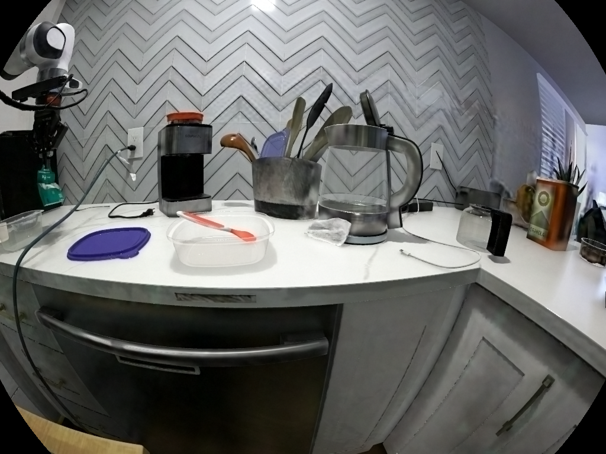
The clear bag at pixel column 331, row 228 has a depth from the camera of 17.8 inches.
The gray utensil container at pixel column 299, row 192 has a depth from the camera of 22.5 inches.
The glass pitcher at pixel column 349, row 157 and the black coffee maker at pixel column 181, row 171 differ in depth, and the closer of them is the glass pitcher.
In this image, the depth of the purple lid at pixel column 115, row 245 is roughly 13.4 inches.
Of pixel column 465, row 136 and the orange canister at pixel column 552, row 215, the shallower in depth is the orange canister at pixel column 552, row 215.
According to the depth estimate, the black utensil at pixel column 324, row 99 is 21.4 inches from the camera.
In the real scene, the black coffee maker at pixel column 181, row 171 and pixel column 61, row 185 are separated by 30.5 inches, point to point.
